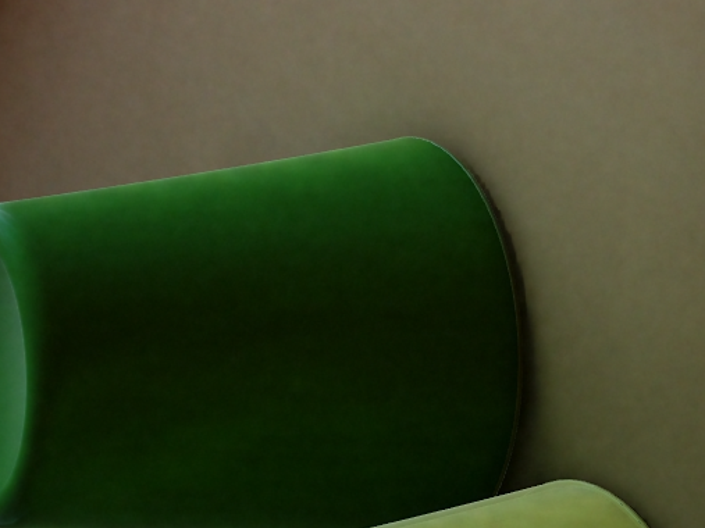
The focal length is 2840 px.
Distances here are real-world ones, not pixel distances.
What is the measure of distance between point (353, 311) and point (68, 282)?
49 millimetres

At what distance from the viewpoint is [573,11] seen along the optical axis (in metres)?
0.48

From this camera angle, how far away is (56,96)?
0.68 metres

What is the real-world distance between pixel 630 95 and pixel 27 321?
0.10 meters

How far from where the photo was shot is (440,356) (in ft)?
1.60

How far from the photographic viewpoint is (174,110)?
24.37 inches

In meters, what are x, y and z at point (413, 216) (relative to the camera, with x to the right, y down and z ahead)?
(0.011, -0.008, 0.494)

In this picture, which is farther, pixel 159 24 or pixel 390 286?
pixel 159 24

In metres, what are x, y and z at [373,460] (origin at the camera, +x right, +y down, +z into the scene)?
(0.004, 0.034, 0.488)

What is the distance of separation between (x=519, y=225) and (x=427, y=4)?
0.05 m

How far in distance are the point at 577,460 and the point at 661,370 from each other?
0.100 ft

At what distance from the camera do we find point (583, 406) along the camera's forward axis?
0.48 m

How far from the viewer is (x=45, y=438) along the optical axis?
1.523 feet

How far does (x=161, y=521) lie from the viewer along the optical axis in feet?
1.60

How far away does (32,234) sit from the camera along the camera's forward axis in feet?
1.55

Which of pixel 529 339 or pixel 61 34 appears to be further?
pixel 61 34

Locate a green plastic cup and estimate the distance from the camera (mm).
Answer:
(95, 389), 465 mm

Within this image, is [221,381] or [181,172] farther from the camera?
[181,172]
